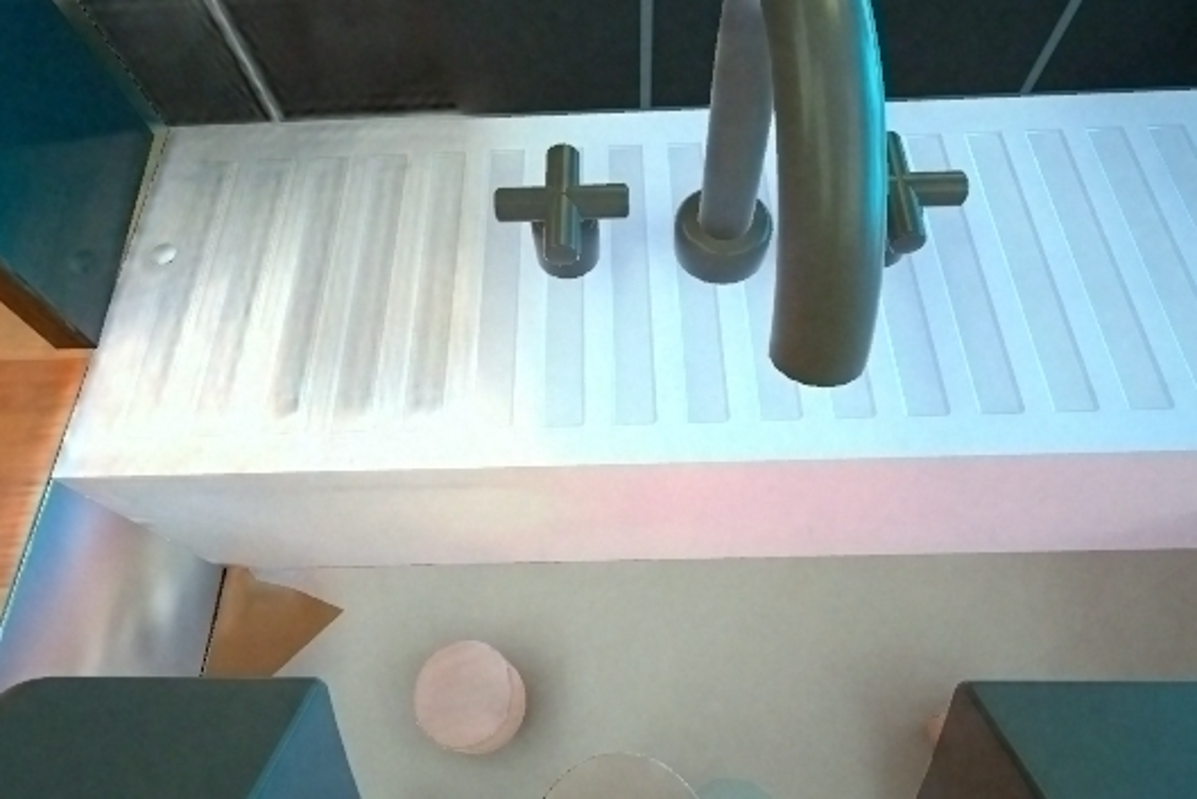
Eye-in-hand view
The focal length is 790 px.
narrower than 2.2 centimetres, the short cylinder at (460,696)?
No.
